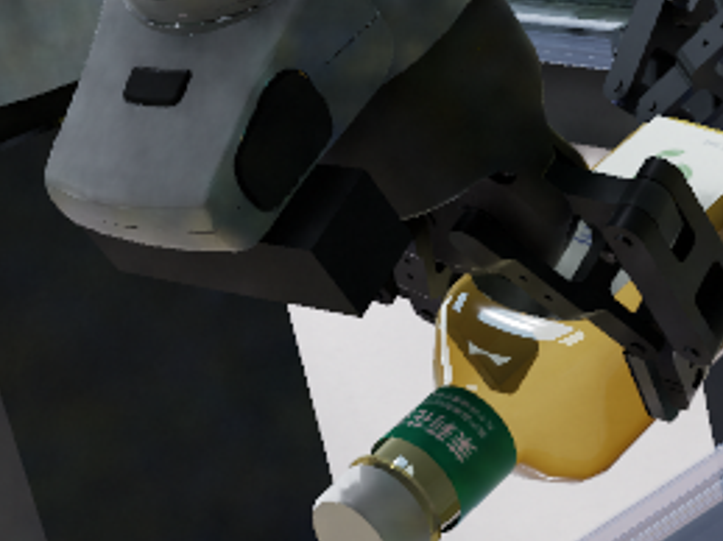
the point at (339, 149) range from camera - 48cm
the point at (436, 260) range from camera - 56cm
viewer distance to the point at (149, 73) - 45cm
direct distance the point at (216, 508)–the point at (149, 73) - 42cm
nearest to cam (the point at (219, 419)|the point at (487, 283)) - the point at (487, 283)
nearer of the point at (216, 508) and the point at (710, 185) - the point at (710, 185)
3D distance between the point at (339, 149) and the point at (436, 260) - 9cm
